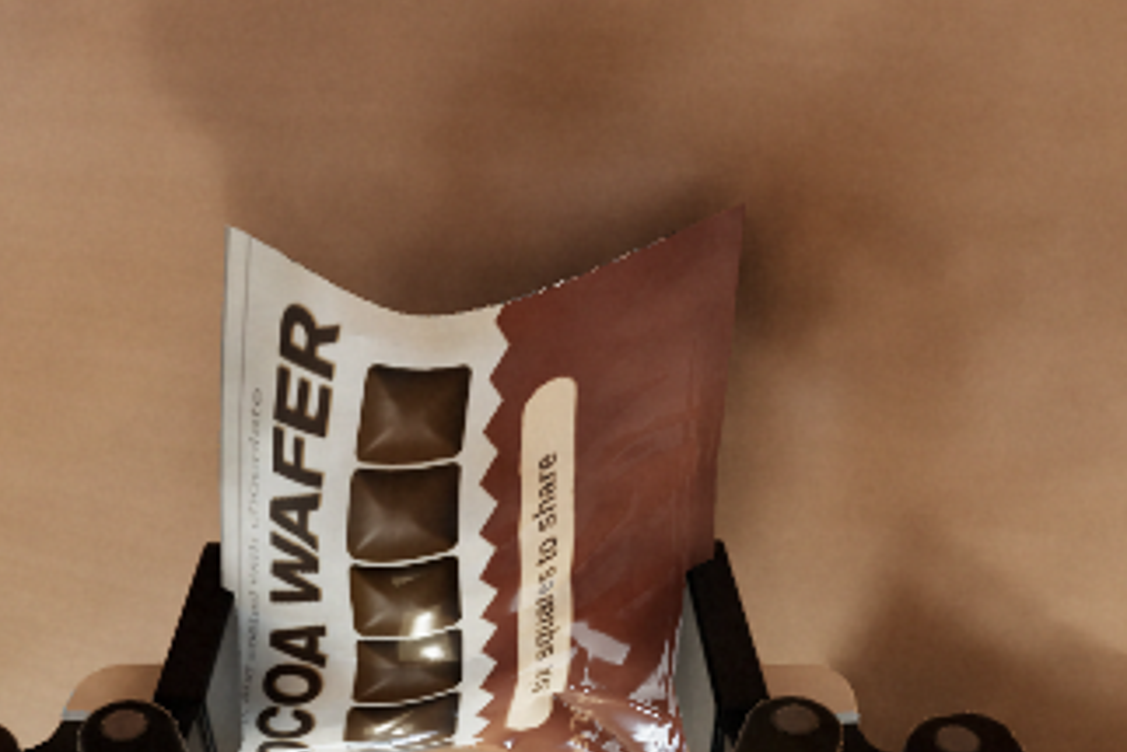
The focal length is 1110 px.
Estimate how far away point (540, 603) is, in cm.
13.6
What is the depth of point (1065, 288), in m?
0.144
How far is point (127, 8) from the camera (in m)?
0.171
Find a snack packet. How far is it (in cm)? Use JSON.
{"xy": [449, 554], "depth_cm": 12.9}
